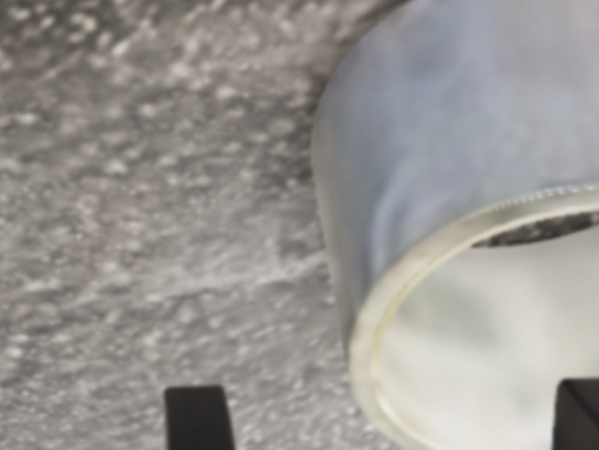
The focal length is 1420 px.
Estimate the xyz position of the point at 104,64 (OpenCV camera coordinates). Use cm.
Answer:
(-3.4, -2.8, 24.7)

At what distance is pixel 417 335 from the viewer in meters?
0.275

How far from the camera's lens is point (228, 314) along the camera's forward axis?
31.2 centimetres

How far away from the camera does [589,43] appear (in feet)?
0.735

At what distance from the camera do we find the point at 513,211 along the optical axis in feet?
0.692

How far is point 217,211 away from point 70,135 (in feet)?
0.121

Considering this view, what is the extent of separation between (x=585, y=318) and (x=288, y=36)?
85 mm

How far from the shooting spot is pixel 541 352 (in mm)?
282

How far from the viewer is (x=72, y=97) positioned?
0.253 meters

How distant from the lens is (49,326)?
1.016ft

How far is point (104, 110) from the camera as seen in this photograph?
256mm

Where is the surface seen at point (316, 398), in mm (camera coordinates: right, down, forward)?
(4, 41, 343)

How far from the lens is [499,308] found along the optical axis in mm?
288

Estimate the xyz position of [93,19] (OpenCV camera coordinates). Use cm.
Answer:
(-3.5, -3.5, 23.8)
